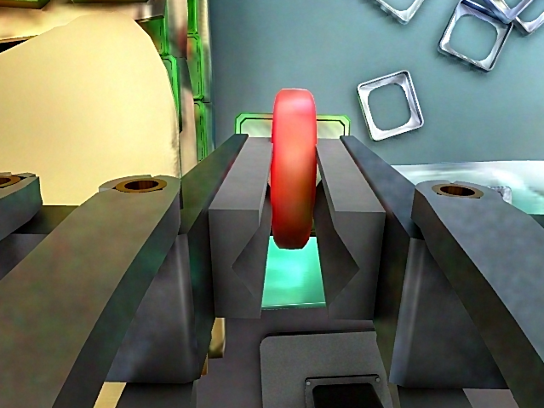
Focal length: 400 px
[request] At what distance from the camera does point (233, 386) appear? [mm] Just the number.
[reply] 1049
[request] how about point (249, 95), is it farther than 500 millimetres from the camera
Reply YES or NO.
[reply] NO
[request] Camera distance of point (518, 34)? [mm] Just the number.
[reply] 309
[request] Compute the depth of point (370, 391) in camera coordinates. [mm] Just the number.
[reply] 942
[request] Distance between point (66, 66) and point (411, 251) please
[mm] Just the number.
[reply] 198
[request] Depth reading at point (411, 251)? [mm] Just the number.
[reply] 47
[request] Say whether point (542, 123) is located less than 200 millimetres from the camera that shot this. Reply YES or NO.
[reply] NO
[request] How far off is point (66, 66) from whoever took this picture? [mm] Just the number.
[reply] 195
